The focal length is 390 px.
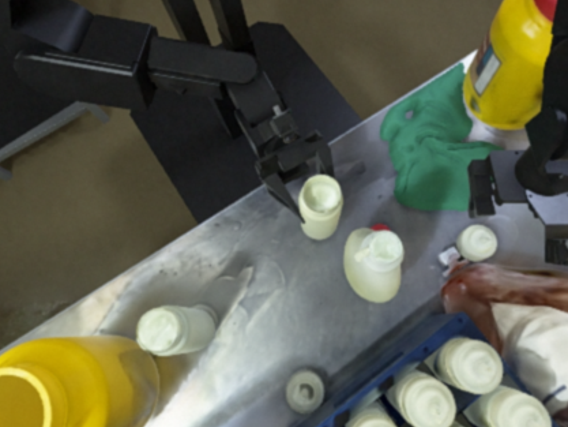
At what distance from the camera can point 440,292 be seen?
1.919 ft

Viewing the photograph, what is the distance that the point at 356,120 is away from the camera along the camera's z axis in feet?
4.04

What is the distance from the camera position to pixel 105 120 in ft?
5.21

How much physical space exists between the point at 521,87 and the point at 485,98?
65 mm

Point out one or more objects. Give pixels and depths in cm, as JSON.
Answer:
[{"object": "pale bottle", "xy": [323, 206], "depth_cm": 49.8}, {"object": "white cap", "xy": [477, 242], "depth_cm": 56.7}, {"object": "white sauce bottle", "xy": [436, 407], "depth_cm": 38.3}, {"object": "green cloth", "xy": [425, 178], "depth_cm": 61.8}, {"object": "off-white nozzle cap", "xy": [303, 399], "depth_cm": 51.7}]

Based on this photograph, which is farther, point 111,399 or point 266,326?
point 266,326

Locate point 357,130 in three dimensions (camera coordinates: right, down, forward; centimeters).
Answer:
(12.9, -14.5, 67.6)

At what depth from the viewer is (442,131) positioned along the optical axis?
0.62 meters

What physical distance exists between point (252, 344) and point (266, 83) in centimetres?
38.6

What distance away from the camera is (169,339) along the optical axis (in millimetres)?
465

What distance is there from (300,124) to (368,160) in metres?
0.62

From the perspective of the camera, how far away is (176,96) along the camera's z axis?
1.32 meters

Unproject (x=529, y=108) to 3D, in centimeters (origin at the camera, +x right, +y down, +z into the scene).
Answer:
(36.5, -15.6, 56.0)

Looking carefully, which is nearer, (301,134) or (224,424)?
(224,424)

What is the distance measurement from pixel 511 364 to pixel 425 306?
0.438 ft

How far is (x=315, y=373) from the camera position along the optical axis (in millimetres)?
572

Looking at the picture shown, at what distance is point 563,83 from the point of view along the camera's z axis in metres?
0.33
